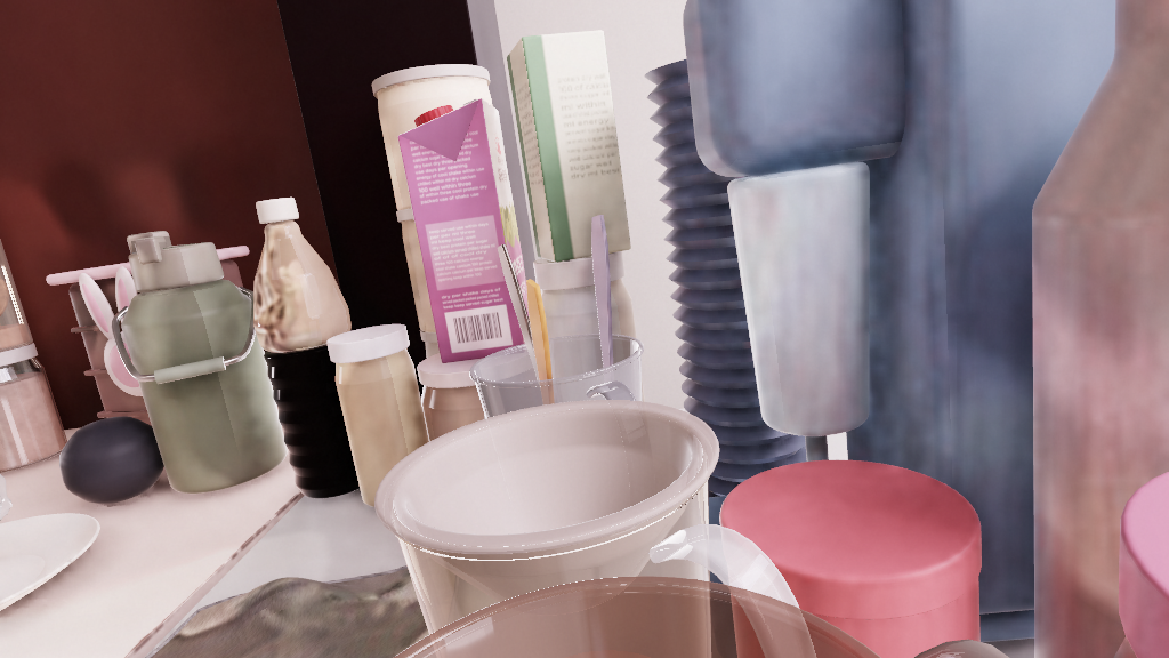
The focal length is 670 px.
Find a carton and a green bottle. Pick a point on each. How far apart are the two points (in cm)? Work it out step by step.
Carton: pixel (569, 105), depth ≈ 45.3 cm
Green bottle: pixel (217, 344), depth ≈ 60.5 cm
Gap in the image plane ≈ 36.2 cm
Depth gap = 60.5 − 45.3 = 15.2 cm
Total distance = √(gap in the image plane² + depth gap²) = √(36.2² + 15.2²) = 39.3 cm
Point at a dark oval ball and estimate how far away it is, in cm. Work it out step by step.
Pixel: (122, 456)
Edges: (97, 420), (122, 501)
Apparent span = √((122 − 97)² + (501 − 420)²) = 85 px
Actual span ≈ 7.9 cm
Distance from the camera = focal length × actual span / apparent span = 670 × 7.9 / 85 = 62.3 cm
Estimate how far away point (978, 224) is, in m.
0.250
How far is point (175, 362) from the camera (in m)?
0.591
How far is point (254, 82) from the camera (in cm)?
83.6
